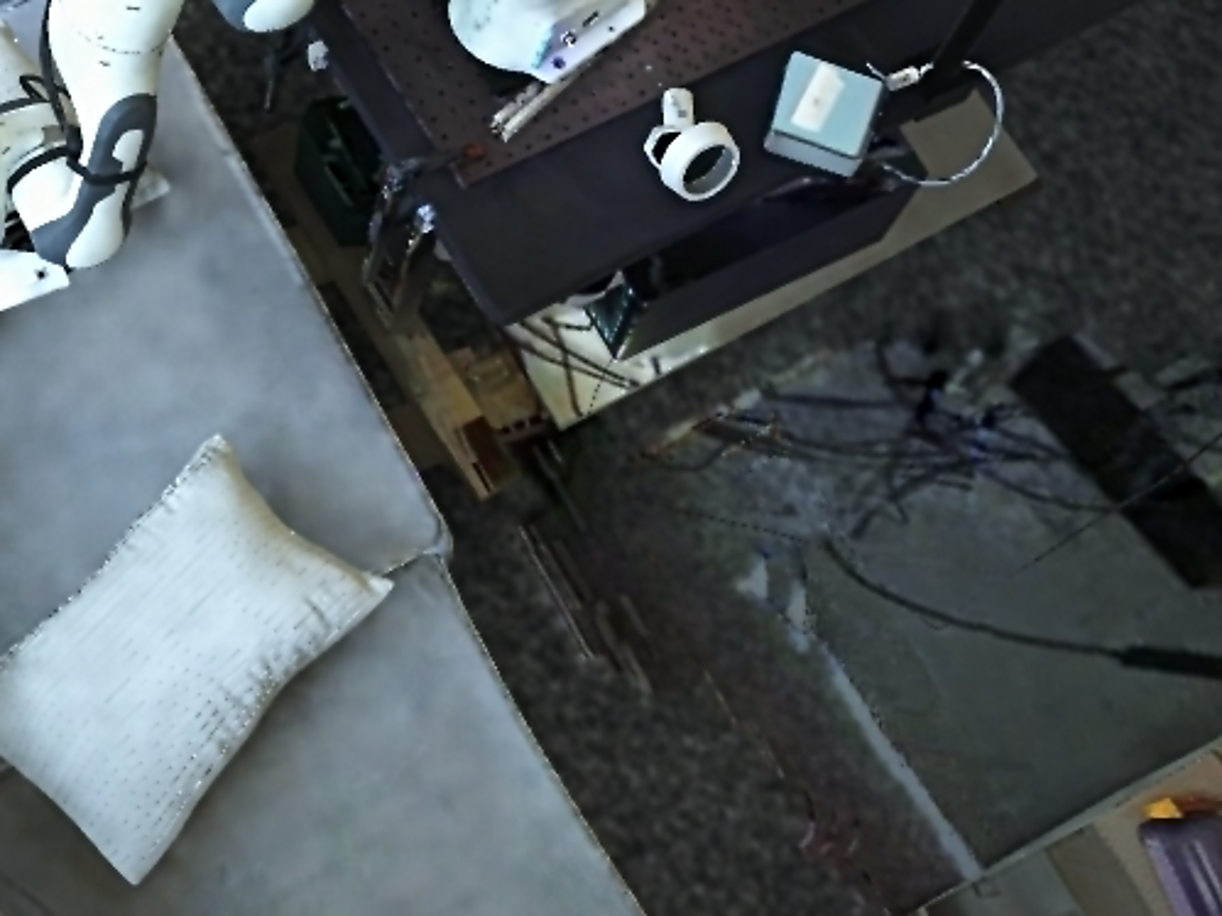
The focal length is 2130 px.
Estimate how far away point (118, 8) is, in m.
1.954
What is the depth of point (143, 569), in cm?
232.0
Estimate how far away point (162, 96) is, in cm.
265.9
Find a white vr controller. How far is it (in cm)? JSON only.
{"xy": [679, 150], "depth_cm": 233.9}
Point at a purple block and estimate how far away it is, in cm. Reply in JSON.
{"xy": [1179, 851], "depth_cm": 228.1}
